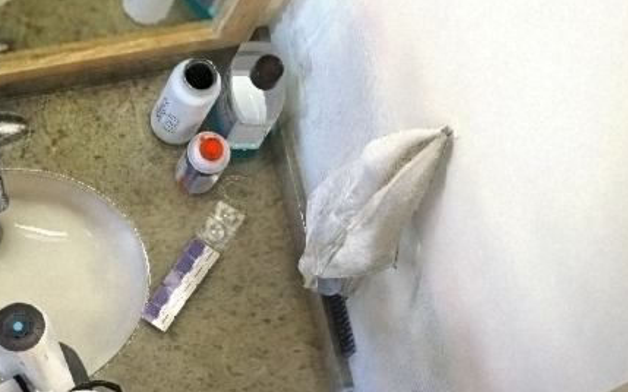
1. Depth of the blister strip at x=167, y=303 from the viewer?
The blister strip at x=167, y=303 sits about 3.64 m away.
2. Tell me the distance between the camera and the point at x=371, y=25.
That's 3.20 m.
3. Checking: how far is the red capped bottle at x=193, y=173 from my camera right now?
Roughly 3.60 m.
